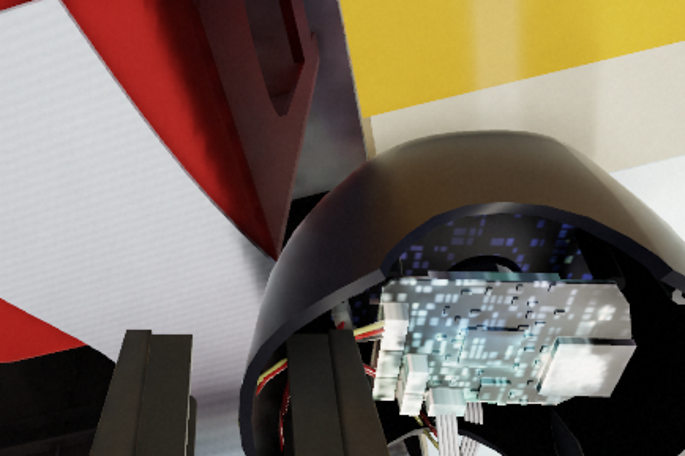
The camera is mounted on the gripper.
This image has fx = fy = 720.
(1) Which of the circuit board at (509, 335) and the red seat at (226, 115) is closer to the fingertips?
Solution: circuit board
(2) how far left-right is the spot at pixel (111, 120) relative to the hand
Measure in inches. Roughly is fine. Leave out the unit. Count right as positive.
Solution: -3
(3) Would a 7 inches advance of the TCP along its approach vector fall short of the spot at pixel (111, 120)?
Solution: Yes
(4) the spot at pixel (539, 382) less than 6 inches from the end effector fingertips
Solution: Yes
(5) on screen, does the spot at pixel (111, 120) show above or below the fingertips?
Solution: Above
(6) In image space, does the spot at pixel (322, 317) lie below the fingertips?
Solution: No
